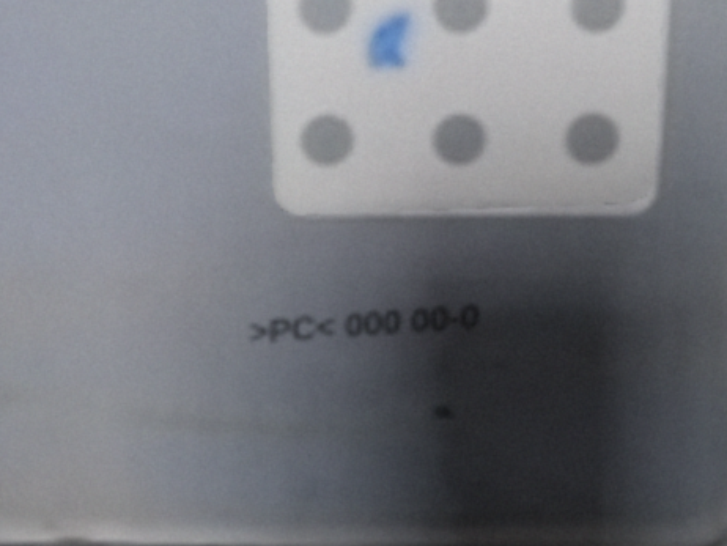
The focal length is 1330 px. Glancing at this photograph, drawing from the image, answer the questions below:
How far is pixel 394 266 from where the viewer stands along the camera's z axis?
104mm

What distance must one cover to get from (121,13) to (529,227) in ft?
0.115

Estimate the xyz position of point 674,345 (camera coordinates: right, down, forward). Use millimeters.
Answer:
(25, 6, 107)

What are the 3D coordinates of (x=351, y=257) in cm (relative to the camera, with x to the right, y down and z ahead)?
(-0.1, -0.1, 10.4)

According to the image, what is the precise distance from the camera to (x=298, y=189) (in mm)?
102

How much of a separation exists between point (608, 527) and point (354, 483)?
0.021 meters

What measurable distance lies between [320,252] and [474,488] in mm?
24

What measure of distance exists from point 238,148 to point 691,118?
3.4cm

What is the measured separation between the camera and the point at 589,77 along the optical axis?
9.9cm

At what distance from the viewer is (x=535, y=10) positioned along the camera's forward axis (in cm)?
9.7

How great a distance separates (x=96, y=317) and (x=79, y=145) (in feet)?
0.046

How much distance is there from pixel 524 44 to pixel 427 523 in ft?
0.132

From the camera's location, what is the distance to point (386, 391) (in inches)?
4.23

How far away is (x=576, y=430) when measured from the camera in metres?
0.109

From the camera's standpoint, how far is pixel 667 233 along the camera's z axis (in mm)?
104

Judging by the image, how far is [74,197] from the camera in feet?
0.333

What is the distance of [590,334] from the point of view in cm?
10.6

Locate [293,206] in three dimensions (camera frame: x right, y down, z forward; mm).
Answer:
(-5, -5, 102)
